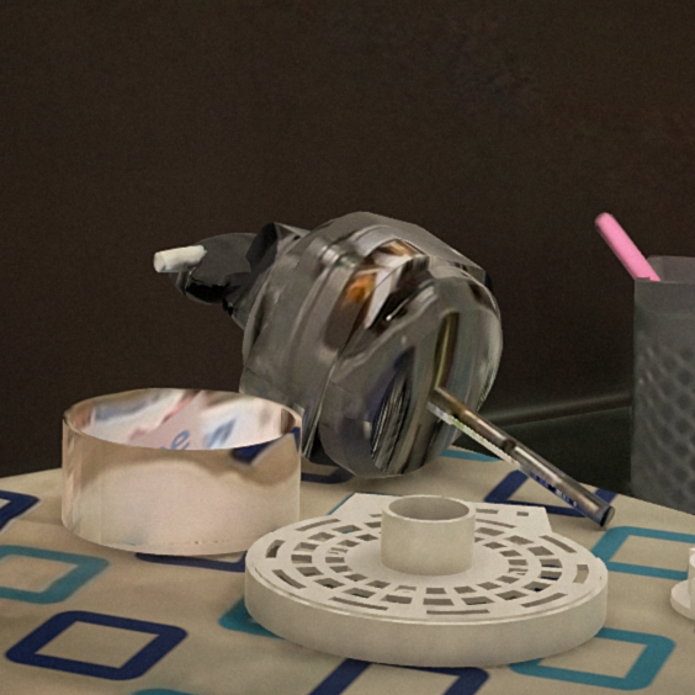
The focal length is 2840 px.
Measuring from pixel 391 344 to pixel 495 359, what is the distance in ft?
0.20

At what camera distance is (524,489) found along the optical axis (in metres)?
1.01

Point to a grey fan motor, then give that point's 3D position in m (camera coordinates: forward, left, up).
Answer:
(376, 404), at (0.980, -0.010, -0.020)

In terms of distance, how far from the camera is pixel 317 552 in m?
0.88

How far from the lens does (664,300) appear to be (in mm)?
1416

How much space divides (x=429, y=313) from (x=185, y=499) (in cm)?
12.1

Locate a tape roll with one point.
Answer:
(210, 494)

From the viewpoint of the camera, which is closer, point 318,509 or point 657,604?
point 657,604

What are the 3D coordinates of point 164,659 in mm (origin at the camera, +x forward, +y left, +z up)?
(826, 53, -91)

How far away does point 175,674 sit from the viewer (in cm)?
81.5

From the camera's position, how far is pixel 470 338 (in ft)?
3.29

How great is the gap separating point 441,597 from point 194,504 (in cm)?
10.8

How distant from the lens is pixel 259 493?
3.038ft

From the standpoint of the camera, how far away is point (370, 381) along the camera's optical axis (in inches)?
38.48

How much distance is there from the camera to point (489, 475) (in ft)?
3.37

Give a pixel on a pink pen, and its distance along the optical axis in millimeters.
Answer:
[609, 234], 1420 millimeters

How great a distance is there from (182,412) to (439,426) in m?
0.10

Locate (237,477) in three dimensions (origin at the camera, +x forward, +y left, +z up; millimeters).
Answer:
(919, 36, -42)

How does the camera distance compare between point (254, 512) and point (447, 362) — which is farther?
point (447, 362)

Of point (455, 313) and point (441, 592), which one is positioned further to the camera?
point (455, 313)
